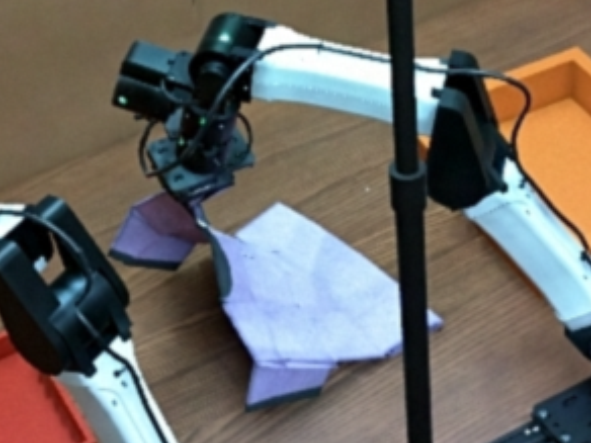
What's the camera depth reading for point (237, 375)? Reply in plain English.
=> Looks like 1.65m.
Distance of point (268, 312) relative to point (150, 241)? Reply in plain English.
=> Just about 0.21m.
From the camera, how far is point (341, 270)? Reply in plain English.
=> Estimated at 1.75m.
How far from the camera would you say point (150, 241) is? Reply in plain English.
=> Approximately 1.72m.
